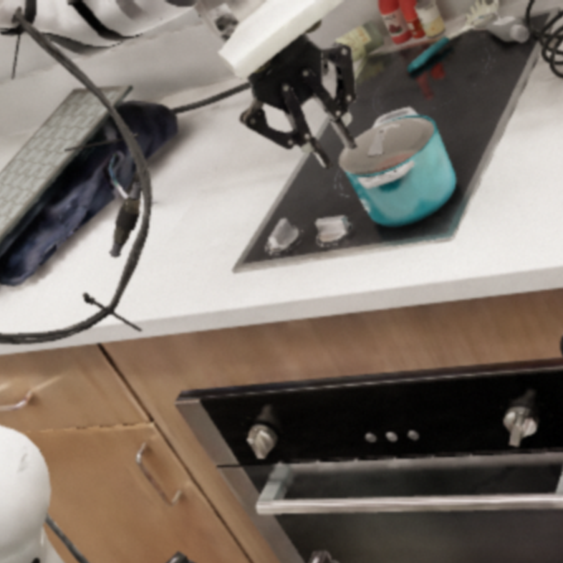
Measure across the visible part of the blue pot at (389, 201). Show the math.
Actual size: about 11.1 cm
Edges: (356, 193), (443, 144)
Size in pixels = sqrt((443 - 356)^2 + (193 - 144)^2) = 100 px
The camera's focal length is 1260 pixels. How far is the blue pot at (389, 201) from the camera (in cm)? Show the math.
Distance = focal length * actual size / size in pixels = 1260 * 11.1 / 100 = 139.9 cm
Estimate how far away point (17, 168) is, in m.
2.03
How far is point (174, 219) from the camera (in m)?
1.74
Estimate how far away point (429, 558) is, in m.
1.68
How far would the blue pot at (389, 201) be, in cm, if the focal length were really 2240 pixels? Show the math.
Distance = focal length * actual size / size in pixels = 2240 * 11.1 / 100 = 248.6 cm
